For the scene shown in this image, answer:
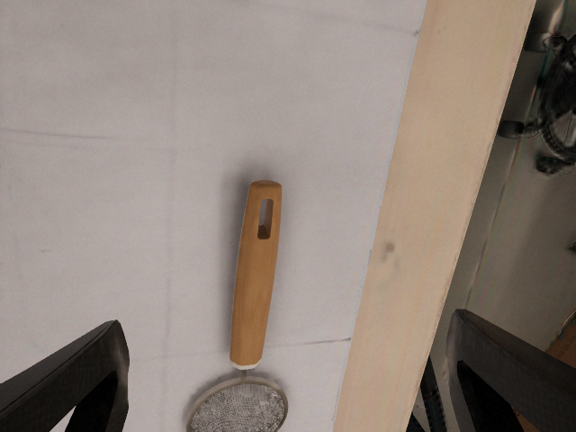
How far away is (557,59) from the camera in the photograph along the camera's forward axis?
2.754ft

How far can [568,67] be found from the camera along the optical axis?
89.8 cm

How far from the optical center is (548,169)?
1.063 metres

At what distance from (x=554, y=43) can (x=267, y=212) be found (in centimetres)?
99.0

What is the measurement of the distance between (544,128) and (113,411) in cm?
105.0

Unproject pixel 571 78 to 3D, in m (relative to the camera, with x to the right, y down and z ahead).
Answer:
(0.668, -0.324, 0.913)

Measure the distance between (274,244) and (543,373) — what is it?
15.3 cm

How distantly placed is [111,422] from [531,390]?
0.085m

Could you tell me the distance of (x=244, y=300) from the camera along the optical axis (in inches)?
8.64

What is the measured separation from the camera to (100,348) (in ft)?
0.277

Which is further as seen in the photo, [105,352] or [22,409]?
[105,352]

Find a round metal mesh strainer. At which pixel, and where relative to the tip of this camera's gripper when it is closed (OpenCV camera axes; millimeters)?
(254, 301), offset (-18, 18, 123)

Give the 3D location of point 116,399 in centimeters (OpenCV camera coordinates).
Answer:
(-4.0, 4.2, 8.9)

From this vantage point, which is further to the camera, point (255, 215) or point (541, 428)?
point (255, 215)

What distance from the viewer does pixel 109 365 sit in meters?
0.087

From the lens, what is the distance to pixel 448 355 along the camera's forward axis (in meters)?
0.099

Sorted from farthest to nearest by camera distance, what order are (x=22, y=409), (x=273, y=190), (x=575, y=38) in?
(x=575, y=38), (x=273, y=190), (x=22, y=409)

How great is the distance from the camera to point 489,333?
8.2cm
